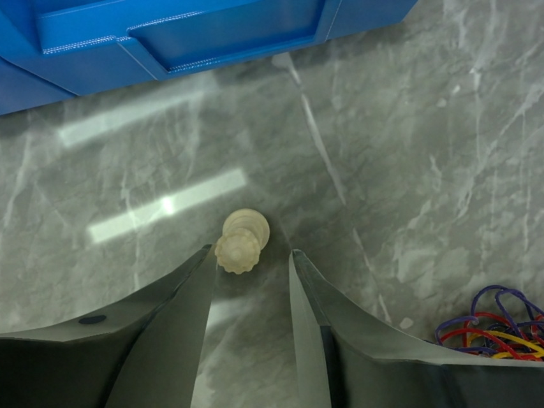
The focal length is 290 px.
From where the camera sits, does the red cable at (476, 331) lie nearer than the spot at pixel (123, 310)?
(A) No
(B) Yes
(A) No
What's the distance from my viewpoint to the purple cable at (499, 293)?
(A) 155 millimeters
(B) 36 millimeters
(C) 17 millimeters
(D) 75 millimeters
(A) 155 millimeters
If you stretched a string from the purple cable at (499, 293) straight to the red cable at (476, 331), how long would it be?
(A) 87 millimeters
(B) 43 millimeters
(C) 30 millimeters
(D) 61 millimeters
(C) 30 millimeters
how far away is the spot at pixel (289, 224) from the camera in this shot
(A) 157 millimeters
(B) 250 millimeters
(A) 157 millimeters
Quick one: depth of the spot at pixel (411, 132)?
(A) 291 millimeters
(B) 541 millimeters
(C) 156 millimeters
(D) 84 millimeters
(C) 156 millimeters
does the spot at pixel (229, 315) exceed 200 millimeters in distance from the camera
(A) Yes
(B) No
(B) No
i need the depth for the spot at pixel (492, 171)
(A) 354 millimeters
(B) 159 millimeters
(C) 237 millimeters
(B) 159 millimeters
